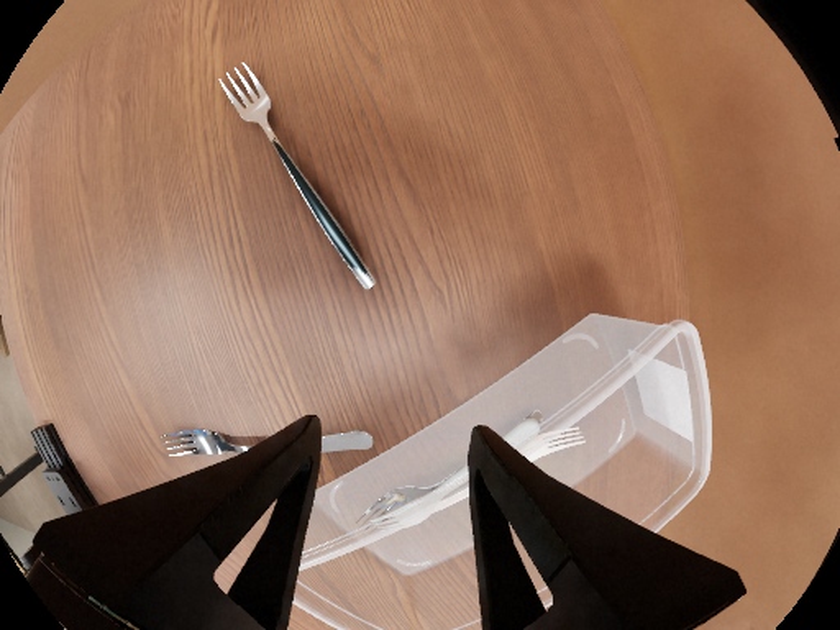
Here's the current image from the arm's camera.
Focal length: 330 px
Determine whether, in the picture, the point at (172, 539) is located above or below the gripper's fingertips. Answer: The point at (172, 539) appears below the gripper's fingertips in the picture.
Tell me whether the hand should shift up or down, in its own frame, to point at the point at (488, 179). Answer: In the gripper's frame, the vertical direction toward the point at (488, 179) is up.
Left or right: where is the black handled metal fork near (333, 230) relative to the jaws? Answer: The black handled metal fork near (333, 230)? left.
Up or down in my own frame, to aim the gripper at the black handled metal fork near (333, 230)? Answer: You'd move up.
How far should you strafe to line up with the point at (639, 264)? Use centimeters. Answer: Estimate: 20.0 cm to the right.
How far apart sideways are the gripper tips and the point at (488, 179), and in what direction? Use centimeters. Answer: Maybe 5.6 cm to the right.
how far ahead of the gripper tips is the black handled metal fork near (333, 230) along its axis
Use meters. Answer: About 0.133 m along the axis.
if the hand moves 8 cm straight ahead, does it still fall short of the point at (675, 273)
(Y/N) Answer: Y
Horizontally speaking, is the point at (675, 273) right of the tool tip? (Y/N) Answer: Y
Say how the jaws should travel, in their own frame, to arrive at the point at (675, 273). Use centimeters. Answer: You'd move 25.4 cm to the right, 1.7 cm up and 16.9 cm forward.
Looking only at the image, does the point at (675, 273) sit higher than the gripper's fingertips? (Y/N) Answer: Y.
